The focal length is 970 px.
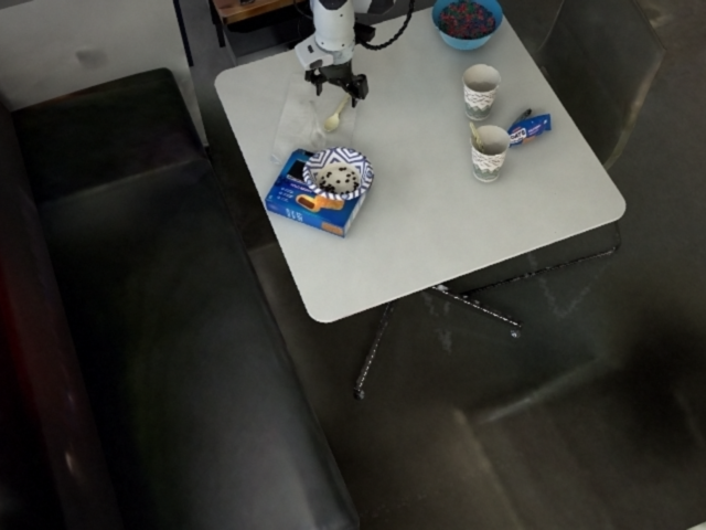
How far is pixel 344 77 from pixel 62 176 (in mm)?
862

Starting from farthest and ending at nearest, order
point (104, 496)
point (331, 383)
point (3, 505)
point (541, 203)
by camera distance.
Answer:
point (331, 383)
point (541, 203)
point (104, 496)
point (3, 505)

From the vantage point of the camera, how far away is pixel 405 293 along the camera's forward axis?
6.805 feet

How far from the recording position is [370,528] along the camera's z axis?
100.83 inches

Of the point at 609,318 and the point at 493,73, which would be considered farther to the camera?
the point at 609,318

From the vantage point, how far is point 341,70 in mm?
2162

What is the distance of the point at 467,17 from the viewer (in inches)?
95.85

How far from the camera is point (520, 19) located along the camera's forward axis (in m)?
3.507

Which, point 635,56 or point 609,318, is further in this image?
point 609,318

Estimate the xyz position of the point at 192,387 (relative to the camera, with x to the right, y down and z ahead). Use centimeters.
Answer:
(-37.3, 28.3, 224.7)

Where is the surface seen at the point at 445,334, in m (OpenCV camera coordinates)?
(0.273, 0.204, 2.853)

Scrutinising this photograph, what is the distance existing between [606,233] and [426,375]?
755 millimetres

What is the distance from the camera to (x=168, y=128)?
2.659m

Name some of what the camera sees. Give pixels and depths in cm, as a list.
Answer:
- blue wrapper (521, 125): 224.1 cm
- zigzag patterned bowl (348, 157): 218.4 cm
- blue bowl (494, 10): 242.7 cm
- paper cup (479, 81): 228.8 cm

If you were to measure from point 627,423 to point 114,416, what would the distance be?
4.601 feet

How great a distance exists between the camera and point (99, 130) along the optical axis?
2.652 m

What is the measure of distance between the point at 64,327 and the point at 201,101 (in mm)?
1272

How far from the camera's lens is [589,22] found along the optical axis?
101.14 inches
